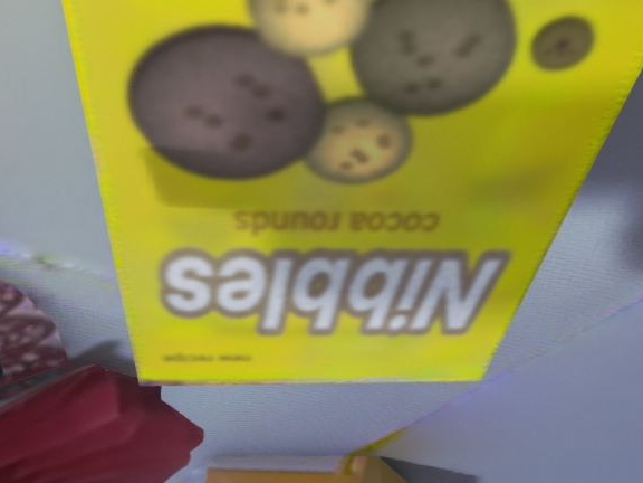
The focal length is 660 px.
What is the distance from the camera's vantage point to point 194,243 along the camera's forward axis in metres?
0.129

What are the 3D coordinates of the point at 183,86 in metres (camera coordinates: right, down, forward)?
(-0.021, -0.024, 0.102)

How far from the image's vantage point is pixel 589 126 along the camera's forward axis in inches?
4.32

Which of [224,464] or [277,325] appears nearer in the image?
[277,325]

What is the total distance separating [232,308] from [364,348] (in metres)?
0.035

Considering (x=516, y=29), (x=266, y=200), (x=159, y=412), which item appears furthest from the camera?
(x=159, y=412)

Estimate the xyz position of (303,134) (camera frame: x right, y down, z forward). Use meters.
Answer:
(-0.003, -0.018, 0.109)

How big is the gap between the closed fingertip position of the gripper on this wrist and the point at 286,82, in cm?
4.3

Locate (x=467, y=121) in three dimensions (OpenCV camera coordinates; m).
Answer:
(0.024, -0.020, 0.108)

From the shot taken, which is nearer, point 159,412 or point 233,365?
point 233,365

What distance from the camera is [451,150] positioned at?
113 mm

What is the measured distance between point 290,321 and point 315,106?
6.0 cm

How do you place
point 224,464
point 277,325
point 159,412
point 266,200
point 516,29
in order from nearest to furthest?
1. point 516,29
2. point 266,200
3. point 277,325
4. point 159,412
5. point 224,464

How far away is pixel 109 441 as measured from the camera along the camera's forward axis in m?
0.244

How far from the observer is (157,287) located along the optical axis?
5.47 inches

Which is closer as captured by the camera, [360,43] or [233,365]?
[360,43]

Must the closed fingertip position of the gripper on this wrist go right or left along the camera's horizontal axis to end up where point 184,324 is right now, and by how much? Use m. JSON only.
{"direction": "left", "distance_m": 0.036}

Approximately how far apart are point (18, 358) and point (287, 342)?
0.147m

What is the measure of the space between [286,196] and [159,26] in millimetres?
38

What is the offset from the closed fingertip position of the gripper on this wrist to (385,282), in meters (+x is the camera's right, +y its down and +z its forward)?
(0.009, -0.001, 0.061)

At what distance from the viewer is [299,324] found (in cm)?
15.0

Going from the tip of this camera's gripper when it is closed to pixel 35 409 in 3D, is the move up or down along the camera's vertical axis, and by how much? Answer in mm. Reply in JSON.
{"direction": "down", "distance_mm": 48}

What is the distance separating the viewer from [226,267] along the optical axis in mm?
135

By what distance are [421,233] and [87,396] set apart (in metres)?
0.154

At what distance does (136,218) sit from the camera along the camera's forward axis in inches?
4.85

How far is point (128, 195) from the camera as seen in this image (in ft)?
0.389

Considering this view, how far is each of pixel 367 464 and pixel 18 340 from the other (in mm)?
185
